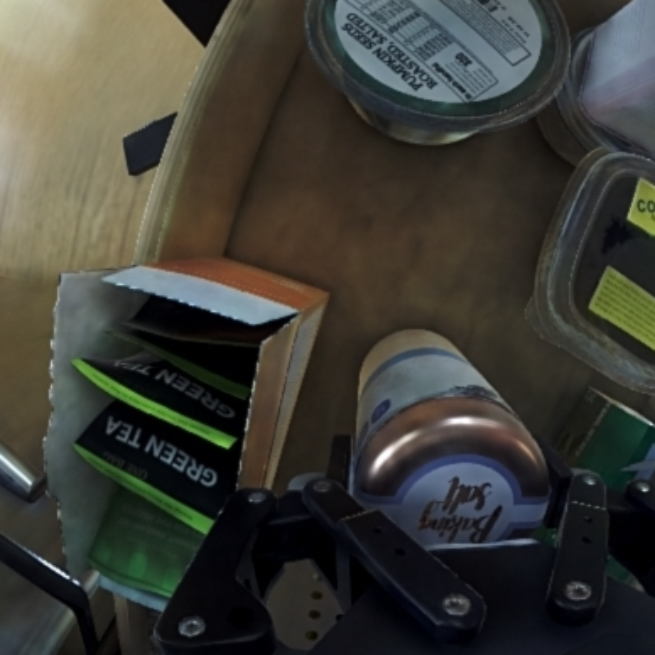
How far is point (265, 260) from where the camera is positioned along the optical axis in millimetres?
246

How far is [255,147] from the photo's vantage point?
0.231 metres

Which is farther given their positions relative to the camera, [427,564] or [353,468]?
[353,468]

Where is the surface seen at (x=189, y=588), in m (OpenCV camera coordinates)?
(-0.030, 0.052, 0.071)

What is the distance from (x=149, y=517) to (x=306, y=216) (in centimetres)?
17.9

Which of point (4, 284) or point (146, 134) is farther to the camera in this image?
point (4, 284)

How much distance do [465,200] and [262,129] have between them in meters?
0.125

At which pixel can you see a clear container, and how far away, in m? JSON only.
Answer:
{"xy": [617, 289], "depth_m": 0.167}

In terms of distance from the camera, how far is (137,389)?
132 millimetres

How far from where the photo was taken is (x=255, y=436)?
124 mm

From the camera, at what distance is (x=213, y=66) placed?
149mm

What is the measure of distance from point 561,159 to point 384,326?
0.511 ft

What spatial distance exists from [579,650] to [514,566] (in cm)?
5.1

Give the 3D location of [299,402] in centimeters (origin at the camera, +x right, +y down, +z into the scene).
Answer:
(-1.8, 4.7, 25.9)

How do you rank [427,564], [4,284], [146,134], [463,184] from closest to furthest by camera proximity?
[427,564]
[463,184]
[146,134]
[4,284]

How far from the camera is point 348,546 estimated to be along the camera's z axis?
0.084 meters

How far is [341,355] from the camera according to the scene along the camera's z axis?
0.252m

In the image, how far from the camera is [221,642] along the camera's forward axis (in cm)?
5.7
